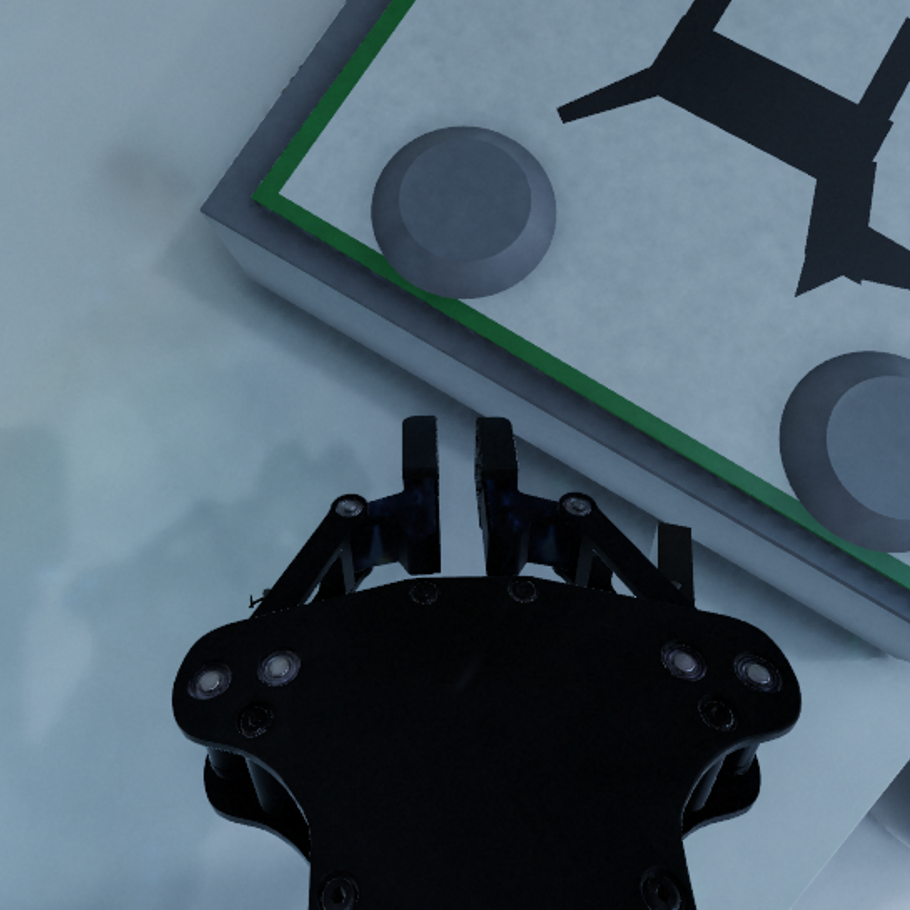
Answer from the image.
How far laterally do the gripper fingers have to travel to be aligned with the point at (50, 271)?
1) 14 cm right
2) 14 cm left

2

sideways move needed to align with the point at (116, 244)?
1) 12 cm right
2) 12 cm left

2

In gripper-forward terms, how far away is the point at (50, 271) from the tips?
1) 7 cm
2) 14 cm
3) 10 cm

3

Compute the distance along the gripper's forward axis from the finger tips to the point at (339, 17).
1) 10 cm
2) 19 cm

1

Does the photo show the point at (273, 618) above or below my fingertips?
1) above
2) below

2

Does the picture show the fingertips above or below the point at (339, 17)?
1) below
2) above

1

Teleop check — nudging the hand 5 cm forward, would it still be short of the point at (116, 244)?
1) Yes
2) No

1

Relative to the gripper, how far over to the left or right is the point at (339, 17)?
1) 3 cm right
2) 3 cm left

2

